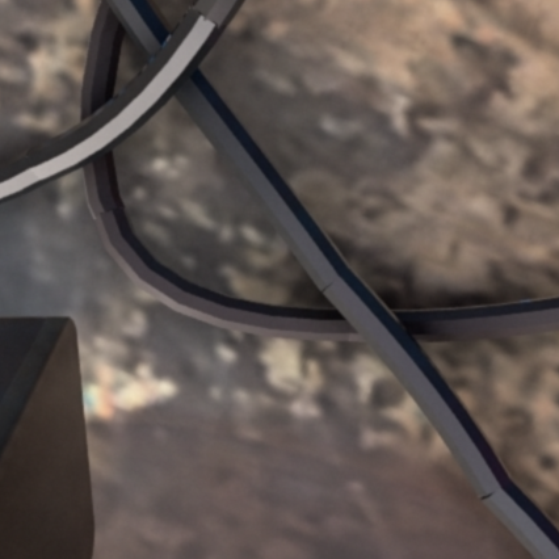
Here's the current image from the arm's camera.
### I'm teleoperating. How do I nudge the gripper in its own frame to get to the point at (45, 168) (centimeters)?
5.6 cm to the left; 2.0 cm down; 13.9 cm forward

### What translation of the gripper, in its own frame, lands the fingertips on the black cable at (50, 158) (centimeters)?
5.4 cm to the left; 1.7 cm down; 13.8 cm forward

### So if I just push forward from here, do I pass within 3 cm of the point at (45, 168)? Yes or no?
no

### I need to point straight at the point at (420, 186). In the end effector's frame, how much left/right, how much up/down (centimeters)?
2.4 cm to the right; 2.5 cm down

